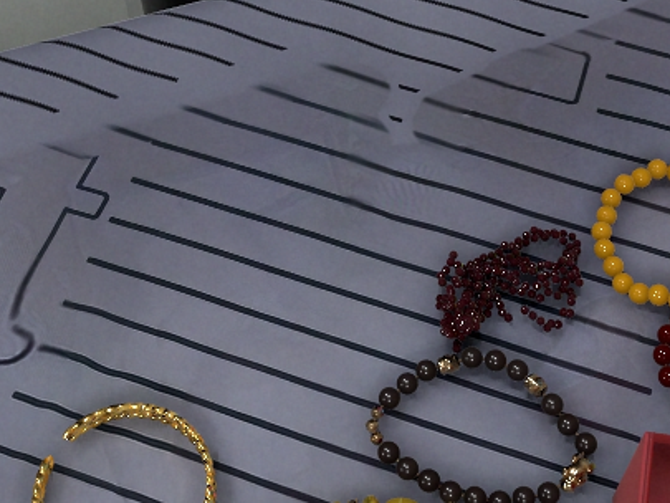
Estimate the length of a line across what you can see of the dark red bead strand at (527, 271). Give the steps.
Physical size ≈ 5.9 cm
Edges: (437, 309), (580, 249)
Size in the image = sqrt((580 - 437)^2 + (309 - 249)^2) = 155 px
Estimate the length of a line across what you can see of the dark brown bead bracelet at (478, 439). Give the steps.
Physical size ≈ 5.5 cm
Edges: (423, 491), (544, 380)
Size in the image = sqrt((544 - 423)^2 + (491 - 380)^2) = 164 px
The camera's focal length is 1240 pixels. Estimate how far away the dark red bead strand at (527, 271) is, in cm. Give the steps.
Depth = focal length * physical size / size in the image = 1240 * 5.9 / 155 = 47.2 cm
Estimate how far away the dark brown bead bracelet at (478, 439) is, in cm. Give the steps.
Depth = focal length * physical size / size in the image = 1240 * 5.5 / 164 = 41.6 cm
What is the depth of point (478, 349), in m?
0.430
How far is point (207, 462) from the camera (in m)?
0.403
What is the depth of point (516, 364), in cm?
42.3
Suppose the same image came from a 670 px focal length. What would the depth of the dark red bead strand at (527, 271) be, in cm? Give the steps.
Depth = focal length * physical size / size in the image = 670 * 5.9 / 155 = 25.5 cm
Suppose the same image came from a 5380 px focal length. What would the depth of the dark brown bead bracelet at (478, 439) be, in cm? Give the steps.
Depth = focal length * physical size / size in the image = 5380 * 5.5 / 164 = 180.4 cm
